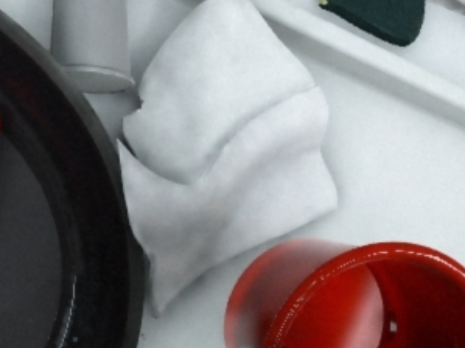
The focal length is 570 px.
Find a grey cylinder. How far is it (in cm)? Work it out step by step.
Pixel: (81, 31)
Edge pixels: (51, 19), (127, 14)
Size in the image = sqrt((127 - 51)**2 + (19 - 14)**2) = 76 px
Actual size ~ 3.9 cm
Distance from the camera = focal length * actual size / size in the image = 570 * 3.9 / 76 = 29.2 cm
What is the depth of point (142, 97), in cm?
31.5
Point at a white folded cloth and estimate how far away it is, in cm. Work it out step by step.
Pixel: (232, 121)
Edge pixels: (150, 63), (262, 243)
Size in the image = sqrt((262 - 150)**2 + (243 - 63)**2) = 212 px
Actual size ~ 12.5 cm
Distance from the camera = focal length * actual size / size in the image = 570 * 12.5 / 212 = 33.6 cm
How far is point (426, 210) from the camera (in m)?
0.396
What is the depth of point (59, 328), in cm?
33.3
